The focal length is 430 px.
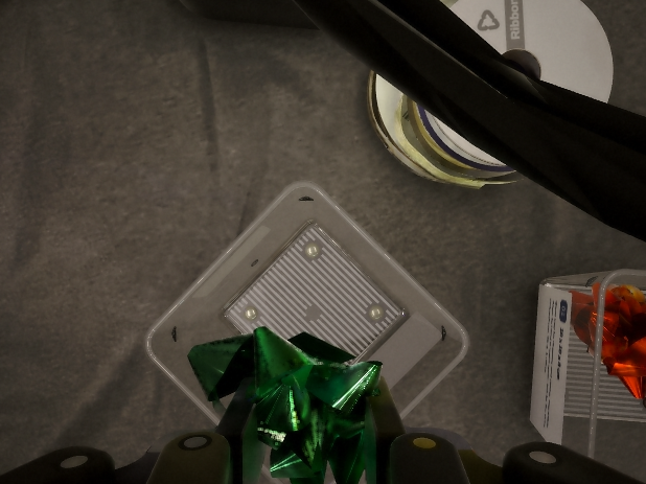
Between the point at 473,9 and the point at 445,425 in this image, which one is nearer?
the point at 473,9

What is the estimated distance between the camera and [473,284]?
0.254 meters

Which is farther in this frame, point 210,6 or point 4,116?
point 4,116

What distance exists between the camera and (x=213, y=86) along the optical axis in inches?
10.06

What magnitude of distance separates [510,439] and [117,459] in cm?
23.3

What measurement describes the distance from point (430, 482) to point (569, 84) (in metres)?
0.189

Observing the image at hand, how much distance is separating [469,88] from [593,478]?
67 mm

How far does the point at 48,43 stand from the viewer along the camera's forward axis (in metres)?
0.259

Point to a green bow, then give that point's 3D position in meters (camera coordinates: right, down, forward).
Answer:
(293, 401), at (-0.007, 0.037, 0.100)

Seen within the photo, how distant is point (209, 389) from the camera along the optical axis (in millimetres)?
113

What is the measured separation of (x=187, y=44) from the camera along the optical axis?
0.255 meters

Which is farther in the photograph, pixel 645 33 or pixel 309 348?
pixel 645 33

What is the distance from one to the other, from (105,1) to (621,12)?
30.1 cm

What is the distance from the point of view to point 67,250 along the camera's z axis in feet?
0.850

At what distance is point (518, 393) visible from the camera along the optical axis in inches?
9.99

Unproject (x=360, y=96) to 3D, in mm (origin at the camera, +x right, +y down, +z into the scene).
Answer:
(22, -85, 254)

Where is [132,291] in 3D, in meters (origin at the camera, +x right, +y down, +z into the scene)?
(-0.114, 0.029, 0.259)

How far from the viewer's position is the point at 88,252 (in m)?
0.258
